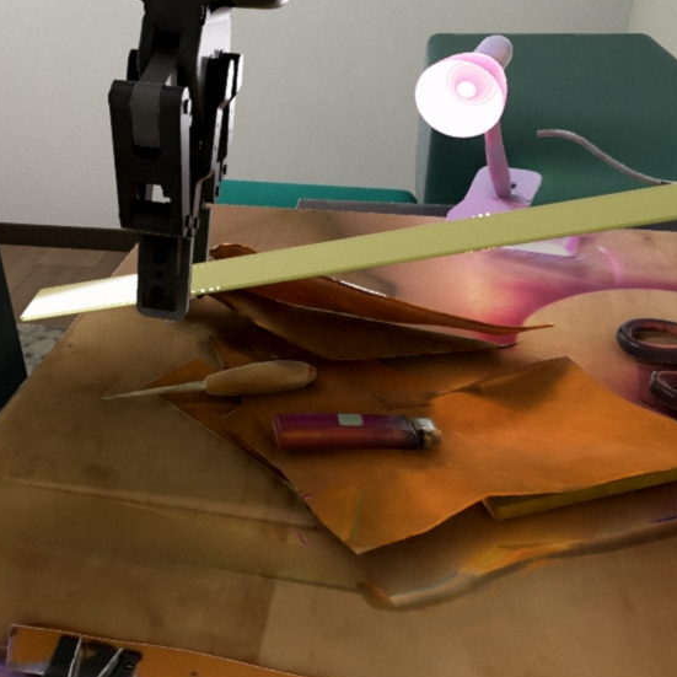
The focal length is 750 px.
Input: The purple lighter at (375, 431) is how far from the wooden handled awl at (256, 385)? I need it in inches.
Output: around 3.2 inches
Input: the yellow green ruler at (361, 254) vs the wooden handled awl at (256, 385), which is further away
Output: the wooden handled awl
Input: Checking: how far is the purple lighter at (375, 431) from my camera right now? I need it in inches.
Output: around 14.3 inches
Input: What is the longest measurement of the purple lighter at (375, 431)? I need it in inches.
Output: around 3.2 inches
